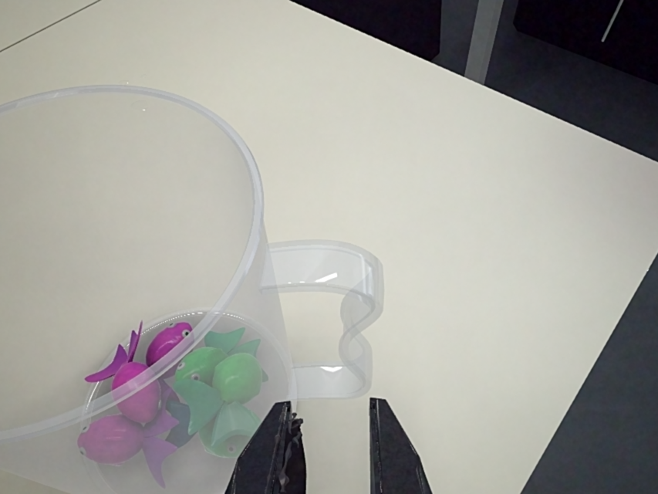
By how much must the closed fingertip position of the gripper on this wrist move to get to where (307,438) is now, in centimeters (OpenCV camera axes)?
(-0.8, 3.6, 7.6)

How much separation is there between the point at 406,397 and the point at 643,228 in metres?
0.145

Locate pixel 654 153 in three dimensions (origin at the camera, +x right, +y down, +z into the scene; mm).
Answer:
(836, -238, 1301)

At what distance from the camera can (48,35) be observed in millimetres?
364

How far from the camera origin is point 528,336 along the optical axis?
215mm

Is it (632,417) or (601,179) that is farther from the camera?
(632,417)

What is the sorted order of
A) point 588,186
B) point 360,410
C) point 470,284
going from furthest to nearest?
point 588,186 > point 470,284 > point 360,410

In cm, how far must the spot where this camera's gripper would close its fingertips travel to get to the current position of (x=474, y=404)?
10.1

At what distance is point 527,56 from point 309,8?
811 mm

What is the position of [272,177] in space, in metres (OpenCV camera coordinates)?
(-0.030, -0.037, 0.275)

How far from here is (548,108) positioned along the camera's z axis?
1419 millimetres

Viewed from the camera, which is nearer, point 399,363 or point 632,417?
point 399,363

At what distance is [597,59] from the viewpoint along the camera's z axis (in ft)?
4.902

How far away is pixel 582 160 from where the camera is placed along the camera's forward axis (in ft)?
0.894

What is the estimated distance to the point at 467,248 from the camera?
0.243m

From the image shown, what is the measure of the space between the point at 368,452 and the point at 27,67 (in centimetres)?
32.4

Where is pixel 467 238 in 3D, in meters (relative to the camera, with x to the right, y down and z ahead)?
(0.067, -0.004, 0.246)

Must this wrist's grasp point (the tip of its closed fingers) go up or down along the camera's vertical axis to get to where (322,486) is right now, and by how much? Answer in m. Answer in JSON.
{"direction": "down", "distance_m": 0.050}

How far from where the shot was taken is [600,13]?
140.6 centimetres

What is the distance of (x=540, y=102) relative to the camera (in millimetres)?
1436

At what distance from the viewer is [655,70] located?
4.613ft

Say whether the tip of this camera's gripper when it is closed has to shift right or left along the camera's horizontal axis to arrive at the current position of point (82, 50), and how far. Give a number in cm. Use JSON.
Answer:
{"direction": "left", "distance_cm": 16.6}

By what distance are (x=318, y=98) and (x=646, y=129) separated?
1.367 meters

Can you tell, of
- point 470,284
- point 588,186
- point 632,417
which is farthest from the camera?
point 632,417

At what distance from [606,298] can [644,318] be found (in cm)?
97.6

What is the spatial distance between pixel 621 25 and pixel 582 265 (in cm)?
147.6

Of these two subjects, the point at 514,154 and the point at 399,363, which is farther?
the point at 514,154
